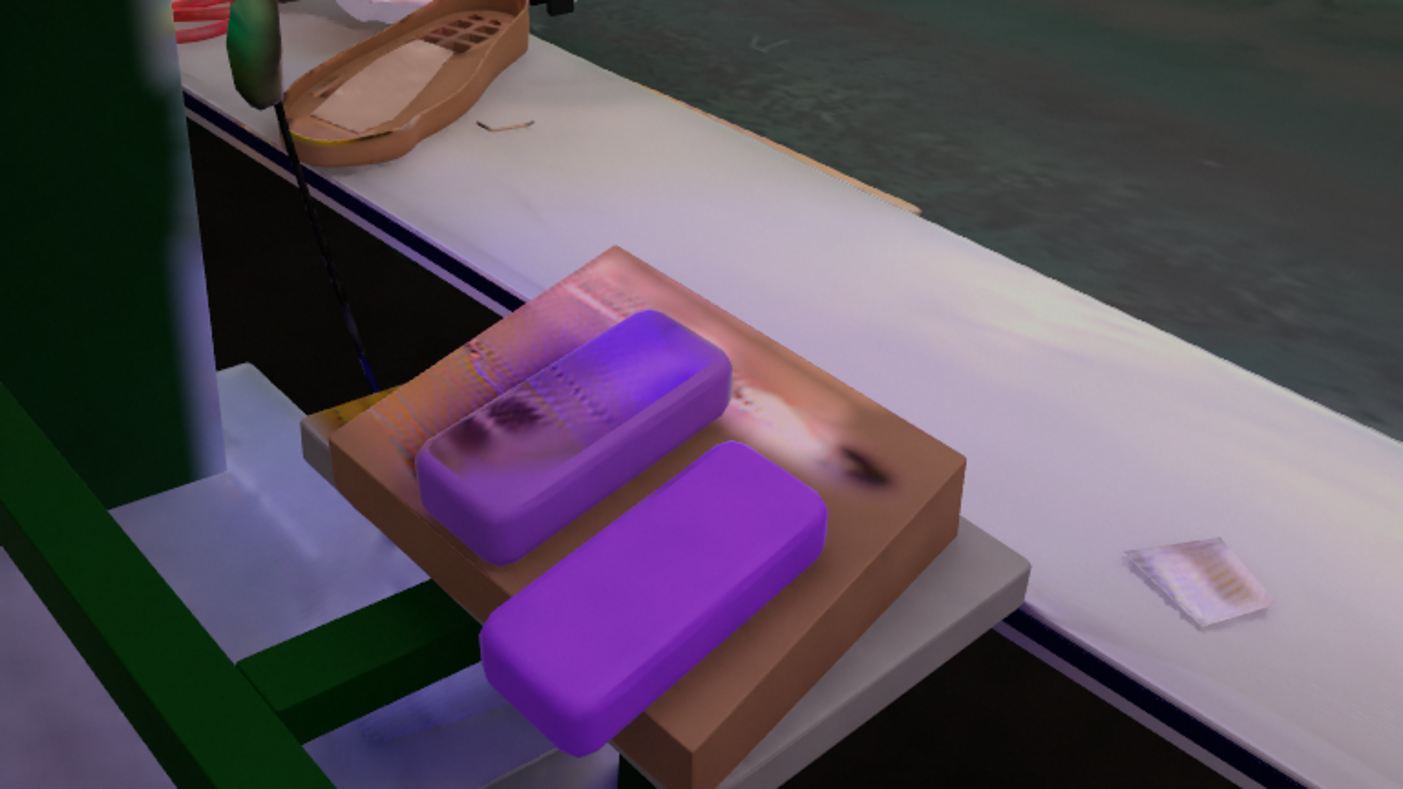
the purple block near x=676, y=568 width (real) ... 52 mm
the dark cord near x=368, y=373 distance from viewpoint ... 817 mm
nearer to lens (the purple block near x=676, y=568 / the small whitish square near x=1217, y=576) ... the purple block
